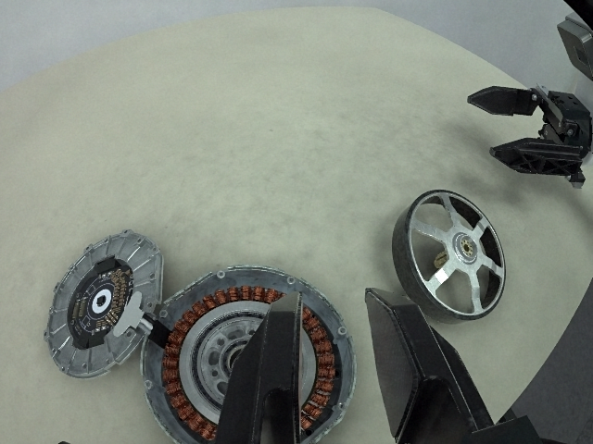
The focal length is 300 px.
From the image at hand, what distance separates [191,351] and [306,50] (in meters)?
0.43

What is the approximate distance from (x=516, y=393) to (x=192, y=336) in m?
0.19

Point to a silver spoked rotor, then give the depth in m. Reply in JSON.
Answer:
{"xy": [461, 240], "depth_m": 0.159}

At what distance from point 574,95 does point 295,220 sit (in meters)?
0.28

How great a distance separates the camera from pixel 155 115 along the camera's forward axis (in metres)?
0.28

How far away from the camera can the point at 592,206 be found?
0.787 ft

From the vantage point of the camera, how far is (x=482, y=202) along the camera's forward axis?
225 mm

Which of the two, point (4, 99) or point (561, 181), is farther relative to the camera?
point (4, 99)

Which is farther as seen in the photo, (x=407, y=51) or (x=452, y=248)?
(x=407, y=51)

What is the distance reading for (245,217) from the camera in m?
0.20

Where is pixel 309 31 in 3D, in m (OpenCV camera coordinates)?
(0.025, -0.352, 0.476)

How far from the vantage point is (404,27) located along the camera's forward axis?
0.58 meters

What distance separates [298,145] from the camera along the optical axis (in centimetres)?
25.3

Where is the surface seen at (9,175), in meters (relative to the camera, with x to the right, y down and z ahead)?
(-0.319, -0.052, 0.221)

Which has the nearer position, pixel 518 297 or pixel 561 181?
pixel 518 297

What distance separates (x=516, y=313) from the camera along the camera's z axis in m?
0.16

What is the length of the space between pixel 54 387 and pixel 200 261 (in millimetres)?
127

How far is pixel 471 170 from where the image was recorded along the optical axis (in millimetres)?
251
